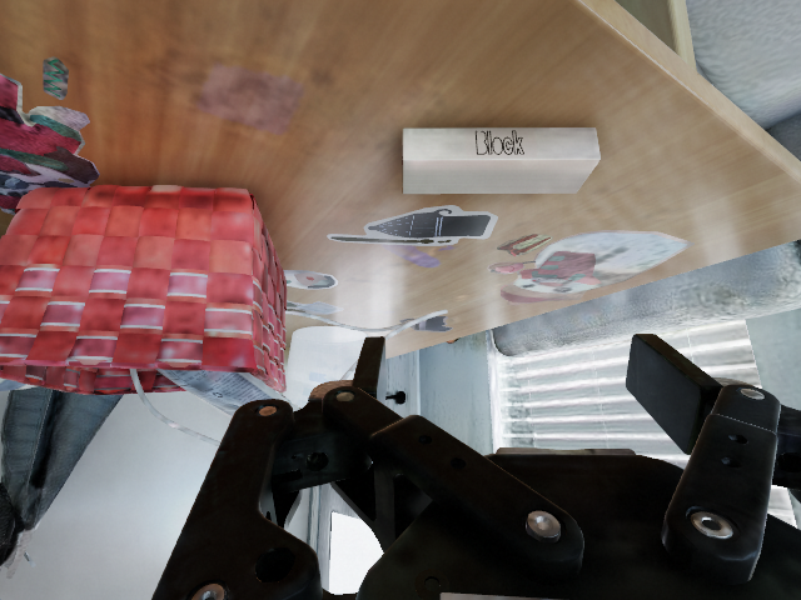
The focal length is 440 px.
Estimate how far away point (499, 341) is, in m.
1.550
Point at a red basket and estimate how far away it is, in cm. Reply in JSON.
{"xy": [143, 264], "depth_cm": 19.2}
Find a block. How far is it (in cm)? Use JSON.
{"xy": [438, 169], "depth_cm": 17.0}
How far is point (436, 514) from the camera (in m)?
0.077
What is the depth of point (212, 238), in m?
0.200
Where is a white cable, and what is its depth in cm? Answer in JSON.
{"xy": [387, 329], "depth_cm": 41.8}
